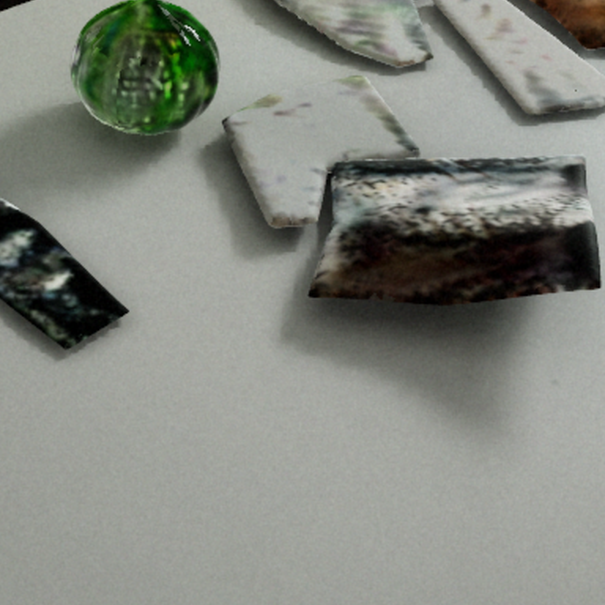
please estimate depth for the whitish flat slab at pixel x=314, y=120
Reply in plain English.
About 46 cm from the camera.
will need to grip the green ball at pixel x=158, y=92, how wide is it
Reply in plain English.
Around 6 cm, I'd say.
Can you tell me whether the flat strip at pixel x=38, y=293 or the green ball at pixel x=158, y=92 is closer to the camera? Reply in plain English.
It's the flat strip.
